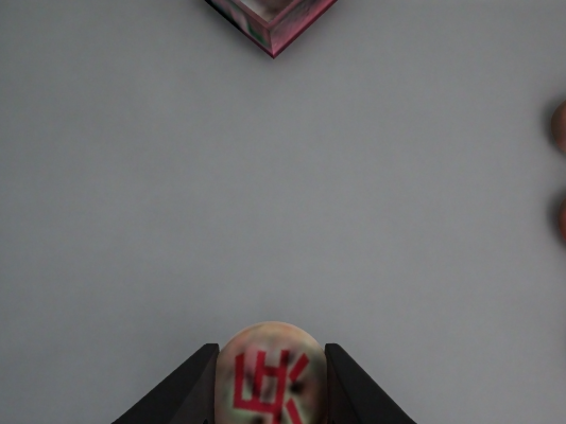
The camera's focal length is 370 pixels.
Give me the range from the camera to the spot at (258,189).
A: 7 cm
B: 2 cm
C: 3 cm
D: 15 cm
D
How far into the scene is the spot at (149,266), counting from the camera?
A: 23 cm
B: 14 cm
B
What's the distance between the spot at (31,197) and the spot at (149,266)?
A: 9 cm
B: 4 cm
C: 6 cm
C
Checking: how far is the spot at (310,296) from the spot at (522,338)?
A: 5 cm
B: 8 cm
B
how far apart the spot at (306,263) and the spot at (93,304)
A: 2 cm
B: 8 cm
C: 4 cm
B
